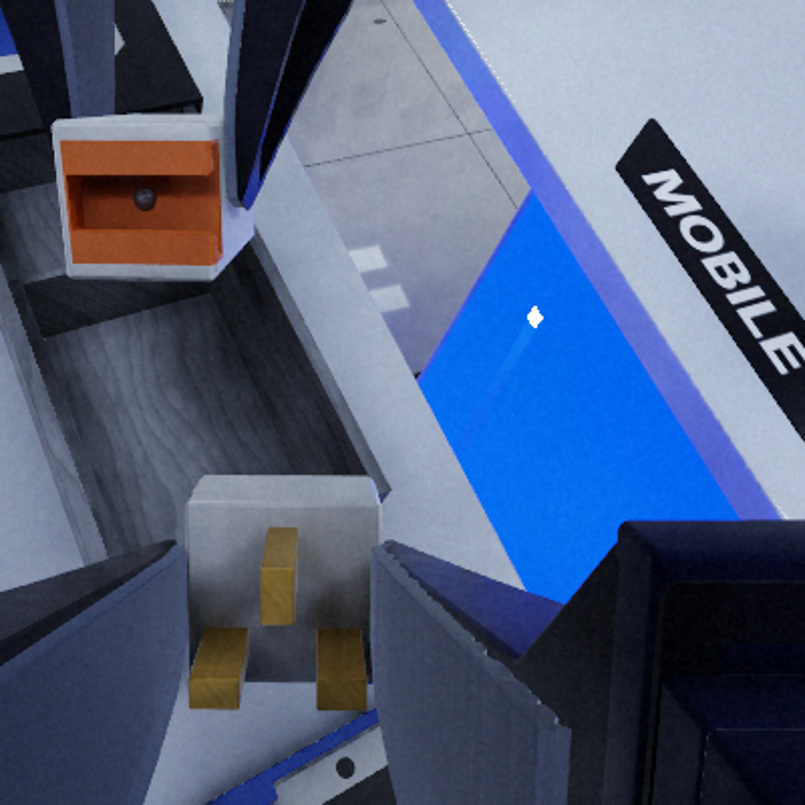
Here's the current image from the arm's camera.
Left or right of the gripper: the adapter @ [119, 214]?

Left

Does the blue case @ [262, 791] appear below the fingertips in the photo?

Yes

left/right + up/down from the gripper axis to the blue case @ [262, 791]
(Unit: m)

Left by 0.007 m / down by 0.070 m

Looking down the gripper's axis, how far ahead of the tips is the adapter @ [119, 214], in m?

~0.036 m

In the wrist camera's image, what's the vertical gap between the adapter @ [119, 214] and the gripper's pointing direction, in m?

Up by 0.052 m

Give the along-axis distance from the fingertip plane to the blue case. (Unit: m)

~0.050 m

